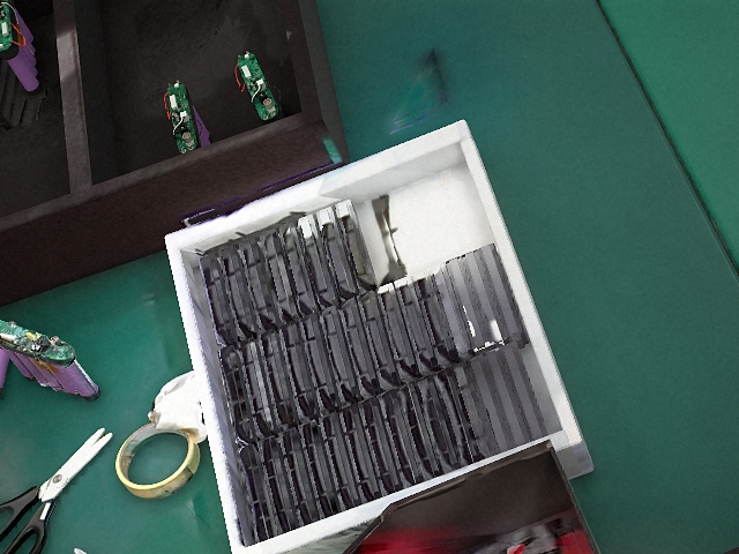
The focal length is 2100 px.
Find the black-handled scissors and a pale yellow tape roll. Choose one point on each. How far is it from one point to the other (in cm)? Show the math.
Black-handled scissors: at (53, 492), depth ≈ 222.3 cm
Pale yellow tape roll: at (139, 438), depth ≈ 222.5 cm
Offset in the image plane ≈ 10.7 cm
Depth offset = 222.5 − 222.3 = 0.2 cm
Straight-line distance = √(offset in the image plane² + depth offset²) = √(10.7² + 0.2²) = 10.7 cm
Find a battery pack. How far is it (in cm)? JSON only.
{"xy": [189, 139], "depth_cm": 232.1}
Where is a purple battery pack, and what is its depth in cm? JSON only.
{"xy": [47, 368], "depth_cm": 228.7}
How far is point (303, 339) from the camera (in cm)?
222.7
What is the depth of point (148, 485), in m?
2.175
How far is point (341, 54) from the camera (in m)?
2.500
